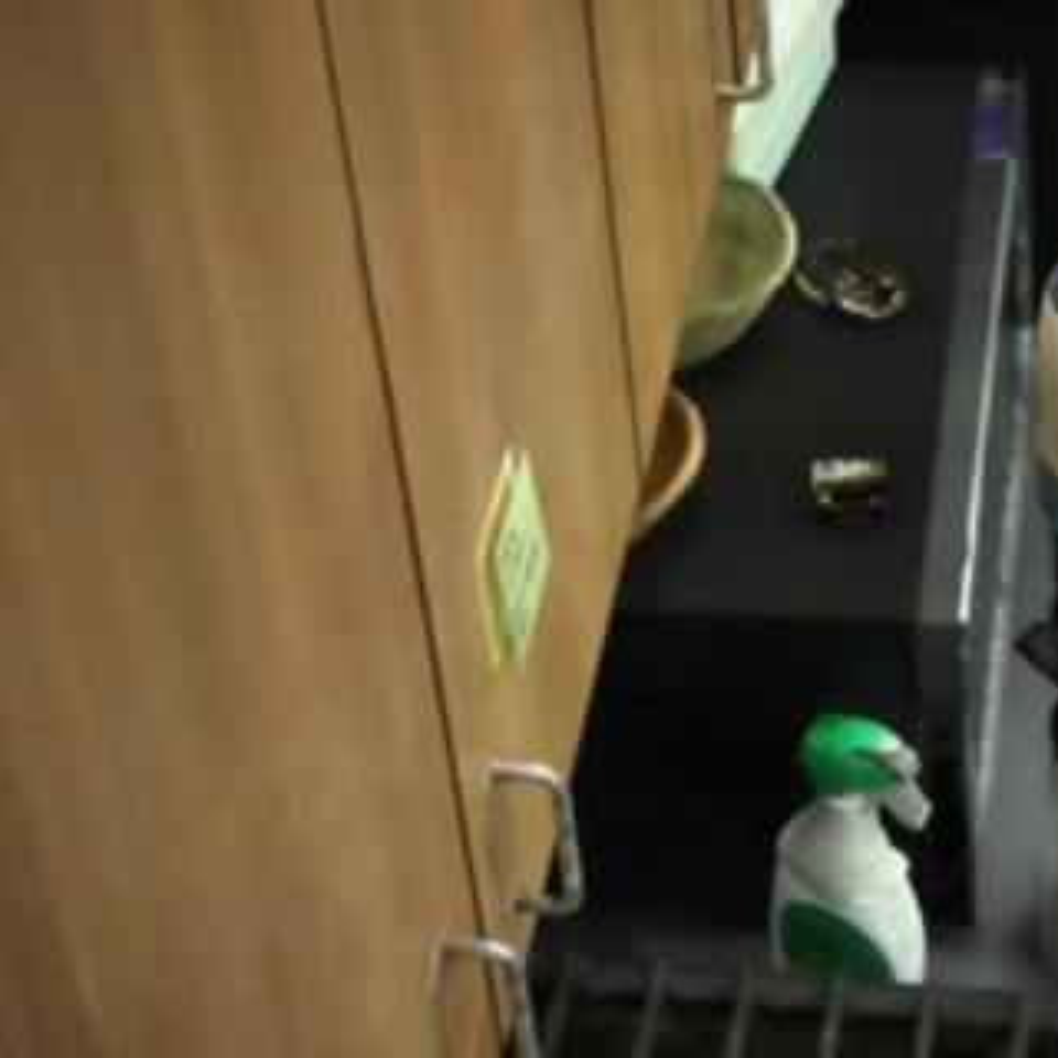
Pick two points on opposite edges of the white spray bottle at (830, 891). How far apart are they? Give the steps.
Real size ≈ 8.7 cm
Edge pixels: (774, 891), (912, 891)
Size in the image = 912 - 774 = 138 px
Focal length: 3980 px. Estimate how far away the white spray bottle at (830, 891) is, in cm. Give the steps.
Depth = focal length * real size / size in the image = 3980 * 8.7 / 138 = 250.9 cm
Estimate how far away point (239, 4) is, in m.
1.390
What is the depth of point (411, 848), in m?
1.730
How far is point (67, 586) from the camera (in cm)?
124.3
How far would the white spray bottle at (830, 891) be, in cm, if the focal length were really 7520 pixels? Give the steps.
Depth = focal length * real size / size in the image = 7520 * 8.7 / 138 = 474.1 cm
